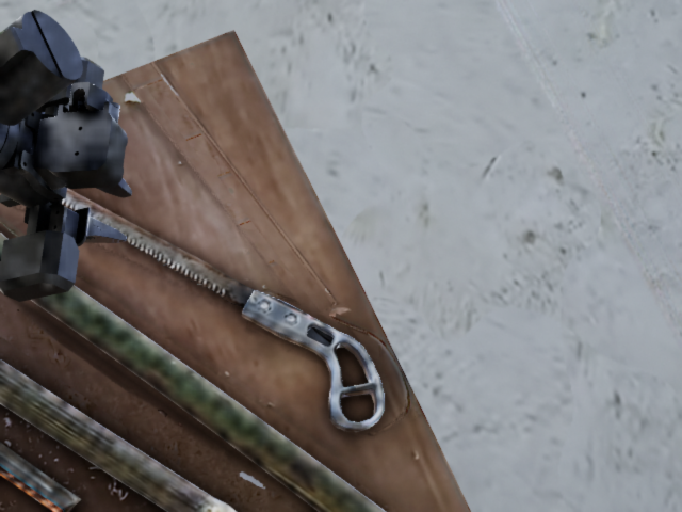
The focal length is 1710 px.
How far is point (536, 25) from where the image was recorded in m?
2.417

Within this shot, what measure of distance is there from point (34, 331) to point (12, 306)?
2.8 cm

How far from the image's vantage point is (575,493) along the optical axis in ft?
7.198

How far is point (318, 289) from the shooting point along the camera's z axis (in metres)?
1.410

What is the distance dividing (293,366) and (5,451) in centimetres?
23.7

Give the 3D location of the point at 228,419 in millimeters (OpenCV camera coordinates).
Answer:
(-87, 127, 1334)

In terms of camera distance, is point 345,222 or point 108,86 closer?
point 108,86

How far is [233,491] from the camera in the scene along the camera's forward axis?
134.7 centimetres

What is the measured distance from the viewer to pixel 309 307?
1404 mm

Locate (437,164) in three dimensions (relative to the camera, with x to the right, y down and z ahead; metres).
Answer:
(0.131, -0.124, 2.326)

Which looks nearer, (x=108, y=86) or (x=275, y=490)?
(x=275, y=490)

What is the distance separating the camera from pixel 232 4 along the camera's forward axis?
93.39 inches

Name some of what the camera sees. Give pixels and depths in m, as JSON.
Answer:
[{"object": "green bamboo pole", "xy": [130, 345], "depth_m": 1.345}, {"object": "pruning saw", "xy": [280, 316], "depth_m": 1.381}]

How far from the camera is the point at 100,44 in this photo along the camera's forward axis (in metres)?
2.329

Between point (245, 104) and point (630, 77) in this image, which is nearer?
point (245, 104)

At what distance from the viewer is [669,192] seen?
7.719ft

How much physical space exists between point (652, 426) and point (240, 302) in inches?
39.16

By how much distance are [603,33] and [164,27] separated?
0.618m
